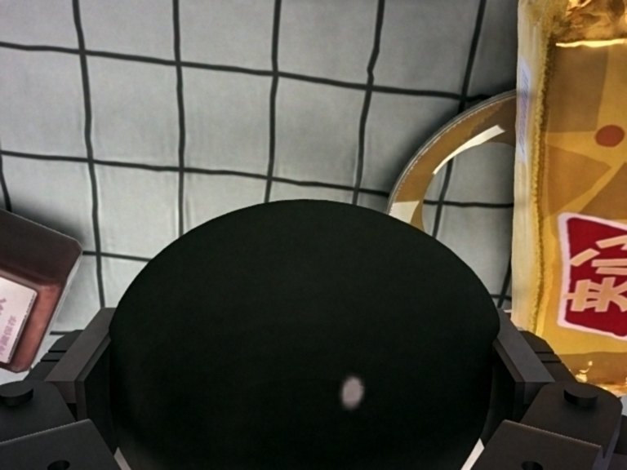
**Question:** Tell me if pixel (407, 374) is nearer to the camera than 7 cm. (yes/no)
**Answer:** No

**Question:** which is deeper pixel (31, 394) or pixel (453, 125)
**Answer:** pixel (453, 125)

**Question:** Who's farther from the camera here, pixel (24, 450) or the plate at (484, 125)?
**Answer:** plate at (484, 125)

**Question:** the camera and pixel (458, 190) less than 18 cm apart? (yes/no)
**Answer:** No

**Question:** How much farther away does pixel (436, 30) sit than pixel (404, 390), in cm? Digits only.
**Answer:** 14.5

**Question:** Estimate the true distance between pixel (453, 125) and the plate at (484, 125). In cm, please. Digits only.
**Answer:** 1.5

